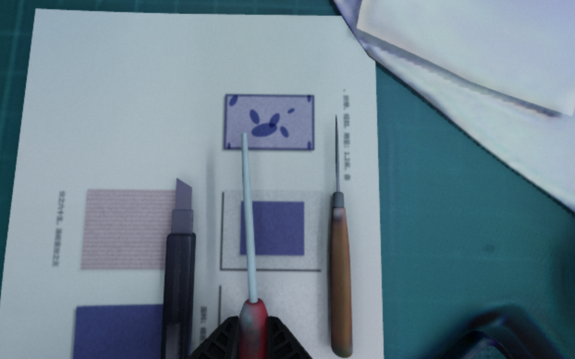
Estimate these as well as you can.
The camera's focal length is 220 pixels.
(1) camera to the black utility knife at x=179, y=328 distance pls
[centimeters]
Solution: Roughly 11.2 cm.
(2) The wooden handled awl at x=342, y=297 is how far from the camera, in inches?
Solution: Roughly 4.7 in.
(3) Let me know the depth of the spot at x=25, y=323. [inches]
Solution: The camera is 4.4 in from the spot at x=25, y=323.
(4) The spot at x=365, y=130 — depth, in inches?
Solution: It's 5.4 in away.
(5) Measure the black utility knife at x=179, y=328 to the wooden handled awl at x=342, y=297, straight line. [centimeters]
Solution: Around 8.6 cm.
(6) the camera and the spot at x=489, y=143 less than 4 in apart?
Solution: no
